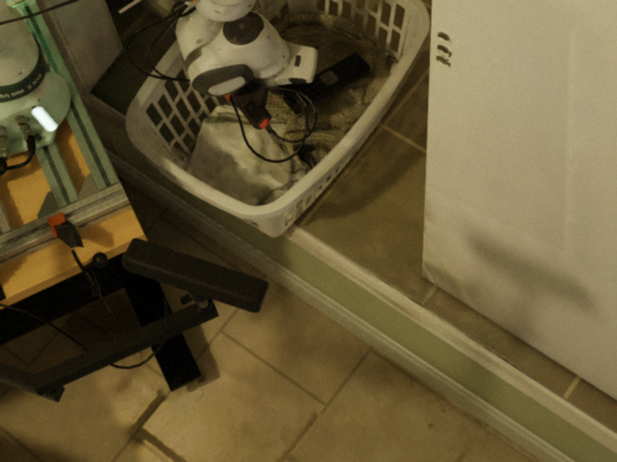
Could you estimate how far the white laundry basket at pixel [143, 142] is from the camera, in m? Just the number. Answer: 2.10
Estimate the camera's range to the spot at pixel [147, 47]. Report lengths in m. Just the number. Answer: 2.51
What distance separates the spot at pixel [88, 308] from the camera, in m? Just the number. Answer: 2.67
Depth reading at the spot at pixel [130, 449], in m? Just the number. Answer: 2.51
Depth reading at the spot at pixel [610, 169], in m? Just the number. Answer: 1.47
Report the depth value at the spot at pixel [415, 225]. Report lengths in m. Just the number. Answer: 2.26
